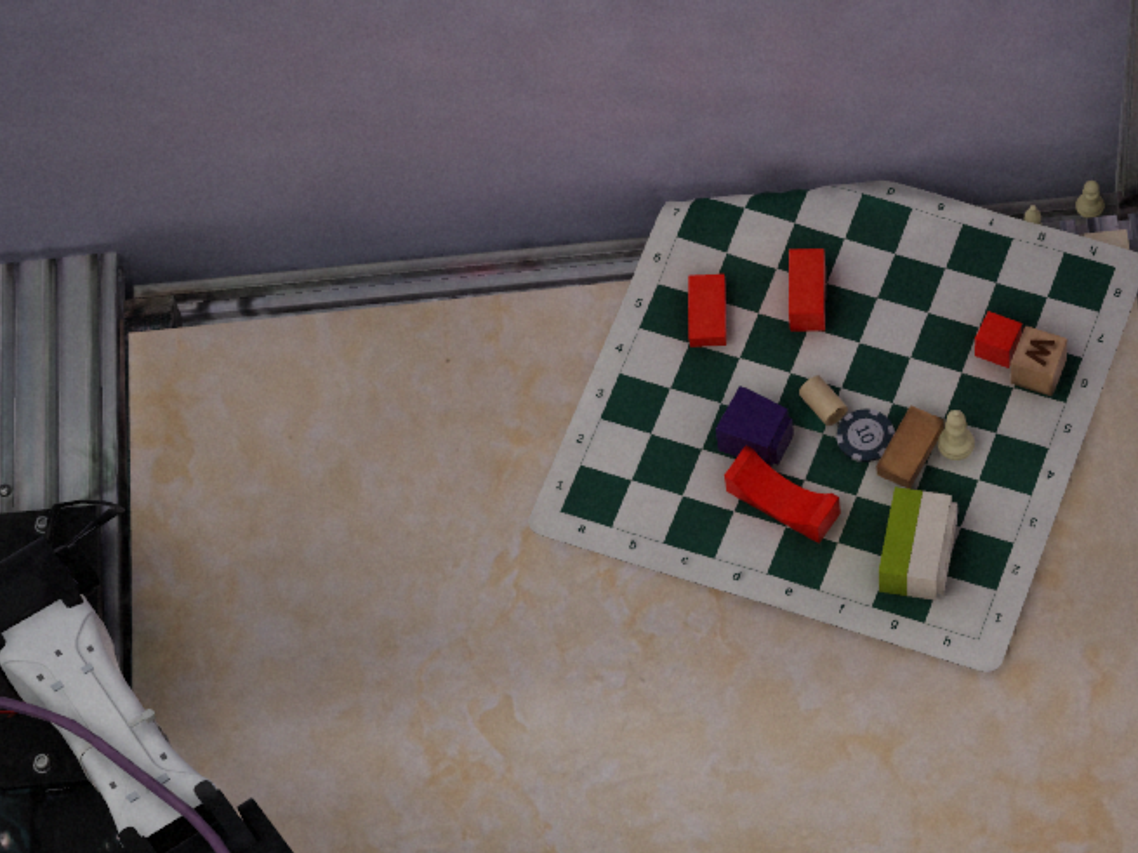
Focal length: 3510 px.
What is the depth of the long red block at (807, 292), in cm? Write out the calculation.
True size ~ 5.8 cm
Edges: (807, 248), (807, 331)
Size in pixels = 331 - 248 = 83 px
Depth = focal length * true size / size in pixels = 3510 * 5.8 / 83 = 245.3 cm
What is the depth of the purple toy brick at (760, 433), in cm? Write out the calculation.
True size ~ 4.9 cm
Edges: (723, 414), (786, 446)
Size in pixels = sqrt((786 - 723)**2 + (446 - 414)**2) = 71 px
Depth = focal length * true size / size in pixels = 3510 * 4.9 / 71 = 242.2 cm
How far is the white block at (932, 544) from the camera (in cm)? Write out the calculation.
True size ~ 7.0 cm
Edges: (923, 597), (942, 493)
Size in pixels = sqrt((942 - 923)**2 + (597 - 493)**2) = 106 px
Depth = focal length * true size / size in pixels = 3510 * 7.0 / 106 = 231.8 cm
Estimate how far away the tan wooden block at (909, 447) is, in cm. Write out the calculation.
True size ~ 5.4 cm
Edges: (891, 481), (929, 413)
Size in pixels = sqrt((929 - 891)**2 + (481 - 413)**2) = 78 px
Depth = focal length * true size / size in pixels = 3510 * 5.4 / 78 = 243.0 cm
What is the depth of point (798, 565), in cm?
236.0
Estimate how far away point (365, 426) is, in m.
2.426
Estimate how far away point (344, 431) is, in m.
2.425
